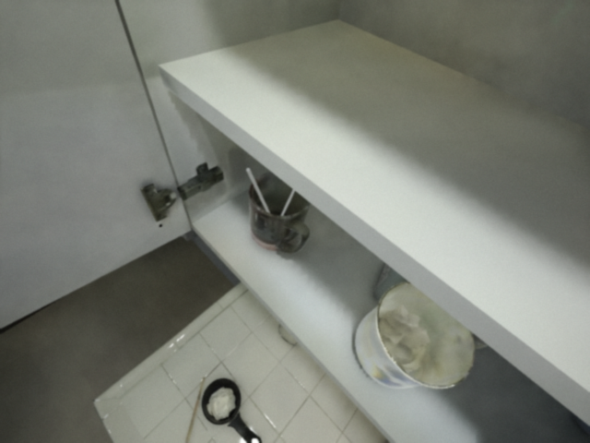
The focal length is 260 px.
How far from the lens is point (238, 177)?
413 millimetres

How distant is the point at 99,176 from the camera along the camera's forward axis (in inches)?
10.17

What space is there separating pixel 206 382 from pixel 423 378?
23.69 inches

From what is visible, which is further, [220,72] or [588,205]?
[220,72]

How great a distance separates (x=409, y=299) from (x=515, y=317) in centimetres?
16.7

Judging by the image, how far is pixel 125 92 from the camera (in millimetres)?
226

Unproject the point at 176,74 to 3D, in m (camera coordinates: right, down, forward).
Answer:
(-0.102, -0.127, 0.223)

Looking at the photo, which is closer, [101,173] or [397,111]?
[397,111]

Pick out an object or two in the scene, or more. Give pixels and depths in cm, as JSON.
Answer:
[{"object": "brown mug", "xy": [279, 204], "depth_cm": 40.7}, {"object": "crumpled white paper", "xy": [225, 401], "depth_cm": 62.4}, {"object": "small black pot", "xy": [247, 436], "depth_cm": 58.5}]

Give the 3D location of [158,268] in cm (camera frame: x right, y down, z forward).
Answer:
(-94.9, 32.3, 179.3)

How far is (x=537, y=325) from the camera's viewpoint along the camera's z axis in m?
0.124

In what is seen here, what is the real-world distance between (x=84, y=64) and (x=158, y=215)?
17.9 centimetres

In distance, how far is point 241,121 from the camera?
19.4 cm

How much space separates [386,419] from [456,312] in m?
0.219

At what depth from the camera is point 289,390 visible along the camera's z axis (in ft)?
2.241

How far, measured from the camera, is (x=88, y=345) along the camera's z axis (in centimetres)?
146.8

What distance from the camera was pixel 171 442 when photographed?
595 mm

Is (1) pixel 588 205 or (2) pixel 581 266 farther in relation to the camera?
(1) pixel 588 205
